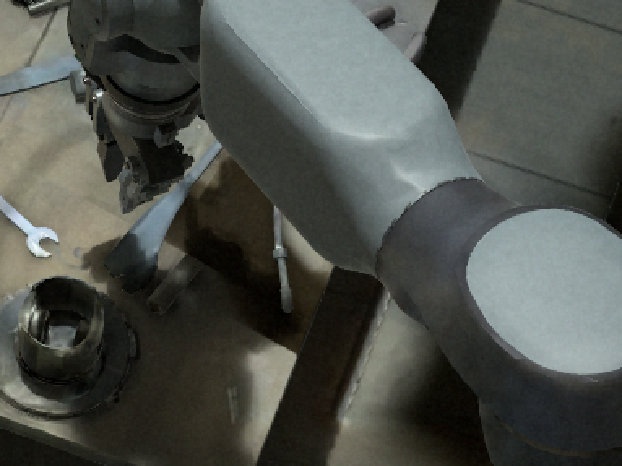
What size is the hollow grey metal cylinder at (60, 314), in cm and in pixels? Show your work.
Actual span ≈ 7.8 cm
Endpoints: (60, 276), (60, 386)
Span in pixels = 386 - 276 = 110 px
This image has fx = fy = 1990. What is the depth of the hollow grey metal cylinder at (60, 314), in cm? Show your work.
Depth = focal length · actual span / span in pixels = 1990 · 7.8 / 110 = 141.1 cm
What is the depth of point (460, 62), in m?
1.854
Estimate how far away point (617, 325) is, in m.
0.851
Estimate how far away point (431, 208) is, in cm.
94.1
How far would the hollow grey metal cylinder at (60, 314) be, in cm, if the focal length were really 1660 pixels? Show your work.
Depth = focal length · actual span / span in pixels = 1660 · 7.8 / 110 = 117.7 cm
